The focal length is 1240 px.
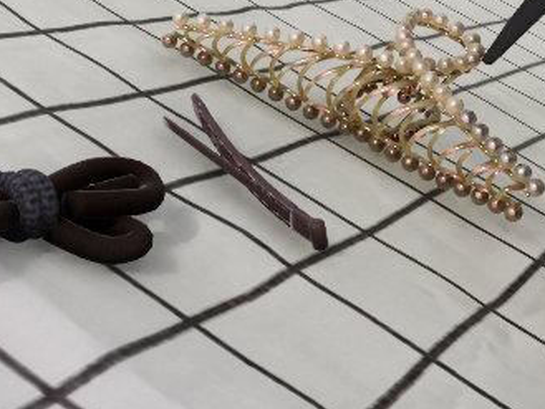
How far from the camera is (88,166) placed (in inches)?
10.65

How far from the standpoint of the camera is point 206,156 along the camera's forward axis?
331mm

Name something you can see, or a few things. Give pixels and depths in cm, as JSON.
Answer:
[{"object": "dark brown hair clip", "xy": [206, 120], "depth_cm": 33.7}, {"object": "dark bow hair accessory", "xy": [100, 232], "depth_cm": 26.4}]

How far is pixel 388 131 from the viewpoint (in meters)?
0.394

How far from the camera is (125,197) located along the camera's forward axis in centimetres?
26.4

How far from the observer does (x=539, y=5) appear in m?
0.364
